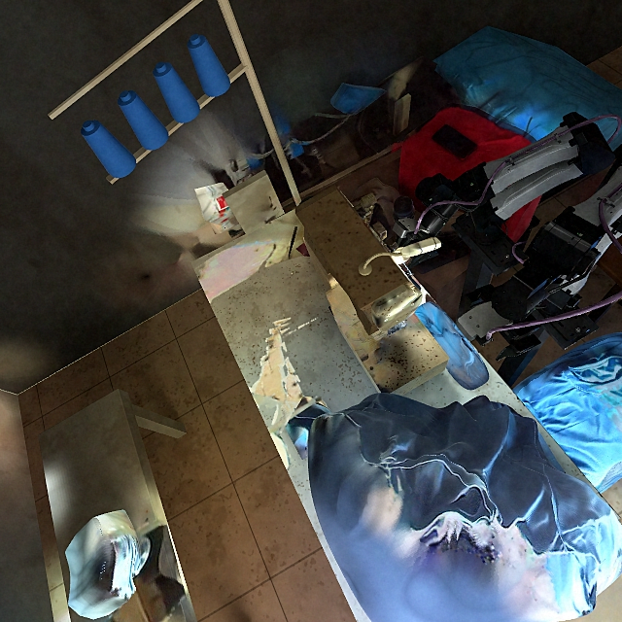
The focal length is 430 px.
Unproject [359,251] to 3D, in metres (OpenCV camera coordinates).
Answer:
(0.103, -0.128, 0.916)

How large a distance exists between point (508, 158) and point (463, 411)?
57.1 cm

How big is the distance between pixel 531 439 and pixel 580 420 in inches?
16.71

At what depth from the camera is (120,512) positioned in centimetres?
134.4

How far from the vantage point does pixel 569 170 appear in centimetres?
96.4

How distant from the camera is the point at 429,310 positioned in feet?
3.88

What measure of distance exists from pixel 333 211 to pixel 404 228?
190 mm

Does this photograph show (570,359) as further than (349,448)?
Yes

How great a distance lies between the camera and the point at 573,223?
658 millimetres

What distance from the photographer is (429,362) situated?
40.49 inches

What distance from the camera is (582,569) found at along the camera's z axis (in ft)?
2.32

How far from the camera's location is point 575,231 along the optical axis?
24.75 inches

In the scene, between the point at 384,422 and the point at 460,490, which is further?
the point at 384,422

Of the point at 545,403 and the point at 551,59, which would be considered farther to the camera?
the point at 551,59

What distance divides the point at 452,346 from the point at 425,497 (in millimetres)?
488

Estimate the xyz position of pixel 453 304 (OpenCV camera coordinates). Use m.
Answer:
(0.582, -0.026, 1.752)

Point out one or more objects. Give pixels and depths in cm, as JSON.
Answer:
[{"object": "brown sewing machine", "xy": [408, 358], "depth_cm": 104.3}, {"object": "crumpled cloth", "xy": [104, 561], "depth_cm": 115.3}]

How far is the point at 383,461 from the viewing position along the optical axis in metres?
0.78
